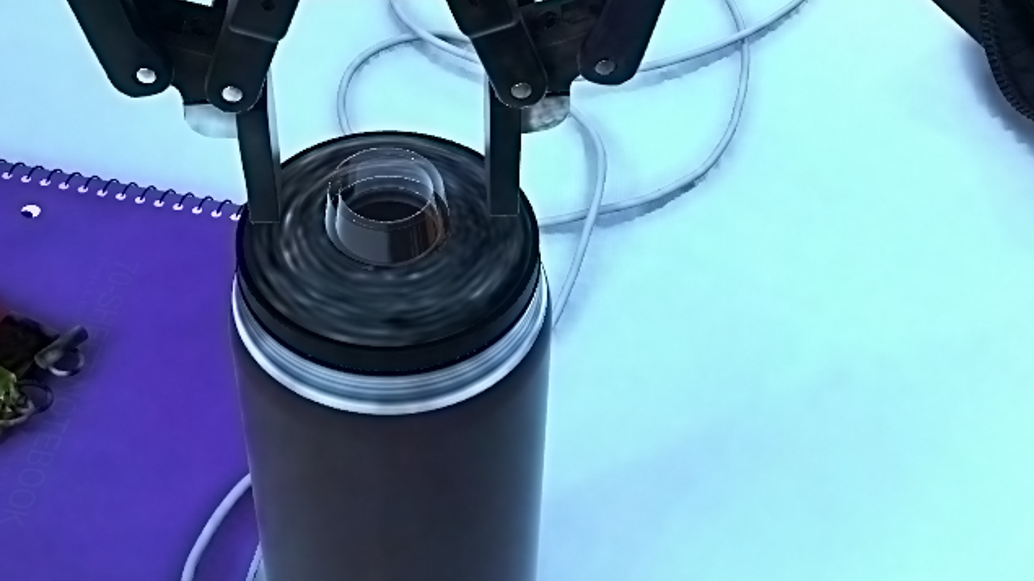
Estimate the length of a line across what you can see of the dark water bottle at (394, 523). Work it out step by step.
Actual size ≈ 8.2 cm
Endpoints: (257, 527), (540, 519)
Size in the image = √((540 − 257)² + (527 − 519)²) = 283 px
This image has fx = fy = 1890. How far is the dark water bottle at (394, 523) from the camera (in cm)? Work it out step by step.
Depth = focal length × actual size / size in the image = 1890 × 8.2 / 283 = 54.8 cm
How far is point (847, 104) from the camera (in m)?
0.839
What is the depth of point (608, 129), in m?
0.821
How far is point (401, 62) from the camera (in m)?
0.839
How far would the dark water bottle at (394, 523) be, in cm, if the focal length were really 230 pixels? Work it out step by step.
Depth = focal length × actual size / size in the image = 230 × 8.2 / 283 = 6.7 cm
